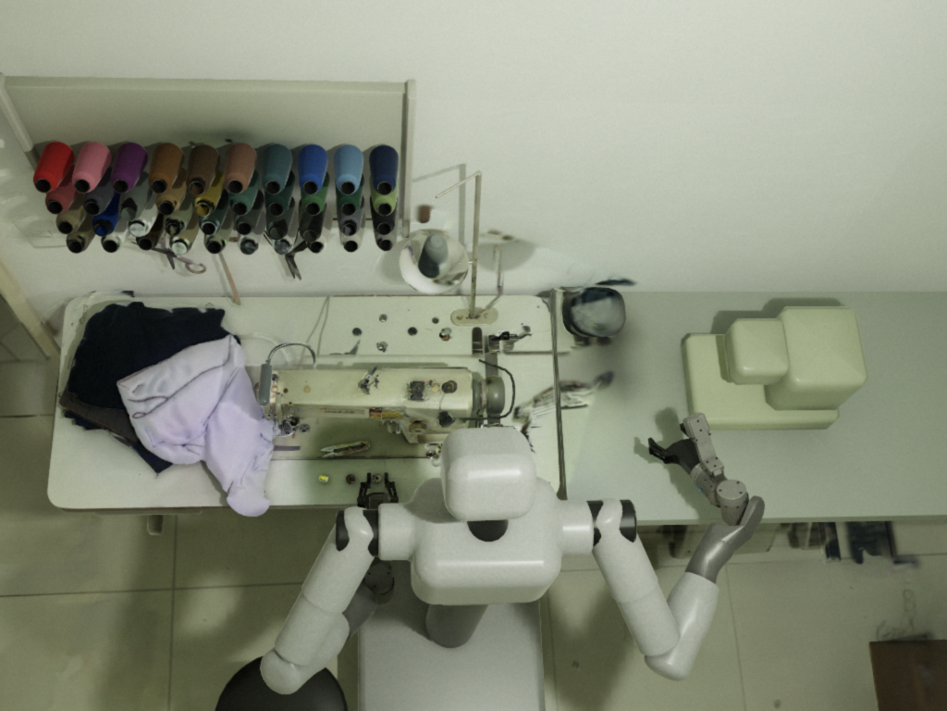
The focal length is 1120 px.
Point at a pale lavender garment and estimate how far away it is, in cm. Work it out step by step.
Position in the image: (171, 412)
Opposite edges: (173, 355), (242, 514)
Span in pixels = sqrt((242 - 173)**2 + (514 - 355)**2) = 173 px
True span ~ 39.0 cm
Distance = focal length * true span / span in pixels = 1120 * 39.0 / 173 = 252.5 cm
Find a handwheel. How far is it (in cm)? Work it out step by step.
Position in the image: (495, 404)
Opposite edges: (494, 376), (495, 414)
Span in pixels = sqrt((495 - 494)**2 + (414 - 376)**2) = 38 px
True span ~ 8.3 cm
Distance = focal length * true span / span in pixels = 1120 * 8.3 / 38 = 244.6 cm
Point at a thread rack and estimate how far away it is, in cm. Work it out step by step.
Position in the image: (80, 126)
Opposite edges: (28, 162), (413, 169)
Span in pixels = sqrt((413 - 28)**2 + (169 - 162)**2) = 385 px
True span ~ 68.5 cm
Distance = focal length * true span / span in pixels = 1120 * 68.5 / 385 = 199.3 cm
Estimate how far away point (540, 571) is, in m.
1.93
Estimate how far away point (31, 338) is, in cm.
283.6
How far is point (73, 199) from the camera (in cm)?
202.2
